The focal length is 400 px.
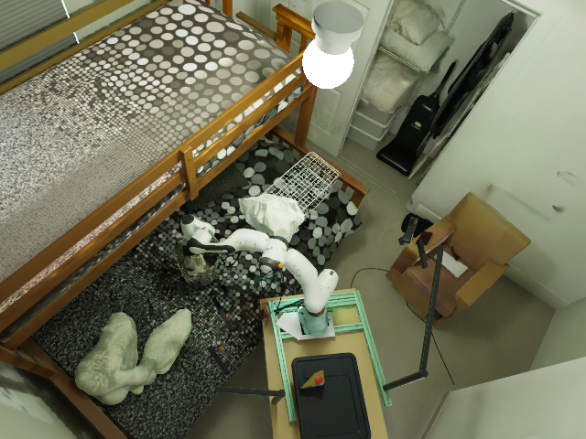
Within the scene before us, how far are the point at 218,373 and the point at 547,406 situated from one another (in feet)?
5.496

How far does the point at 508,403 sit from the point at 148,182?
2.171 metres

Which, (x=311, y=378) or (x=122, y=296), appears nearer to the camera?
(x=311, y=378)

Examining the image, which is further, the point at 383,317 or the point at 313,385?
the point at 383,317

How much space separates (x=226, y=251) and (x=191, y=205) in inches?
30.88

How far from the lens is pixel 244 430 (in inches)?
110.26

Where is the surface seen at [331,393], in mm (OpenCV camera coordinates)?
(197, 889, 2065)

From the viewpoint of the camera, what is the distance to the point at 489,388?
2.536 meters

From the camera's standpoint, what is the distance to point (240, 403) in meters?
2.879

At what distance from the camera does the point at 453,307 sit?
2972 millimetres

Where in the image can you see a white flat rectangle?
(448, 262)

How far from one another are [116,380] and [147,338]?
0.917ft

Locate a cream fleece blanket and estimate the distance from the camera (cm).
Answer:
[96, 376], 196.1 cm

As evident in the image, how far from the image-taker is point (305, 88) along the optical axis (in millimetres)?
2403

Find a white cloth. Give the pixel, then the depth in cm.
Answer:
(282, 210), 230.5 cm

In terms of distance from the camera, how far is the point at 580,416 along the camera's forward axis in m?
1.664

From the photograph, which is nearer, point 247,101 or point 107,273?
point 247,101

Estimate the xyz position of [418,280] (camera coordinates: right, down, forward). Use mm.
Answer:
(940, 456, 3056)

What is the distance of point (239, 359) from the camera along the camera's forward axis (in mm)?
2461

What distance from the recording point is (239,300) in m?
2.459
